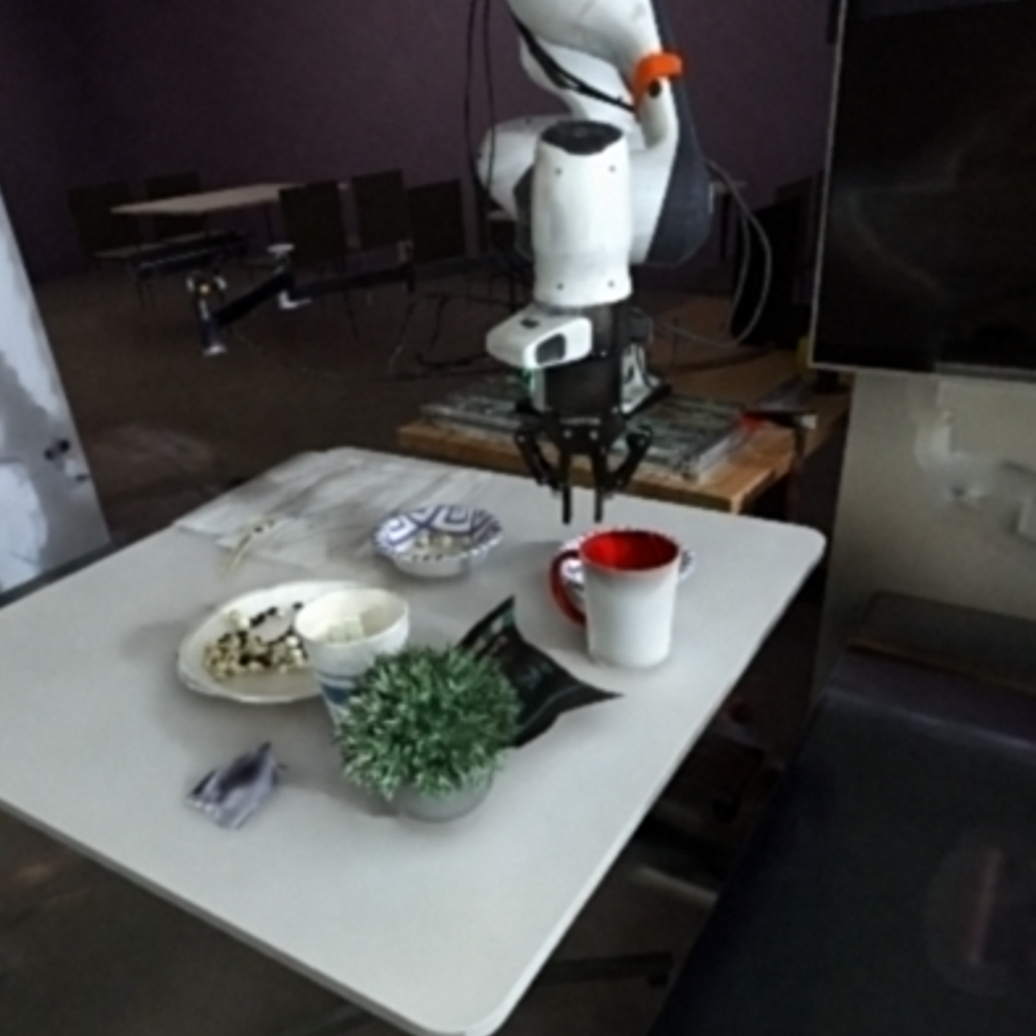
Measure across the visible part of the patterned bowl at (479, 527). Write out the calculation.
Physical size ≈ 14.4 cm
Edges: (371, 541), (498, 541)
Size in the image = 498 - 371 = 127 px
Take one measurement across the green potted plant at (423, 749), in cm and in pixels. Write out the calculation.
Physical size ≈ 12.5 cm
Edges: (407, 816), (449, 648)
Size in the image = √((449 - 407)² + (816 - 648)²) = 173 px
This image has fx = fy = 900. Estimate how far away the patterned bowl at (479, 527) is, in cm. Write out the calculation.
Distance from the camera = focal length × physical size / size in the image = 900 × 14.4 / 127 = 102.0 cm
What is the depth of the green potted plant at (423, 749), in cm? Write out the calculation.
Distance from the camera = focal length × physical size / size in the image = 900 × 12.5 / 173 = 65.0 cm
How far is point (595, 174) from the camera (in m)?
0.718
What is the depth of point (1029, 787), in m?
1.012
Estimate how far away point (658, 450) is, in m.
1.252
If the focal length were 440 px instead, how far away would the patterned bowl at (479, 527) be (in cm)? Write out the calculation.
Distance from the camera = focal length × physical size / size in the image = 440 × 14.4 / 127 = 49.9 cm
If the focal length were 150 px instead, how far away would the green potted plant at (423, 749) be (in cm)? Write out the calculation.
Distance from the camera = focal length × physical size / size in the image = 150 × 12.5 / 173 = 10.8 cm
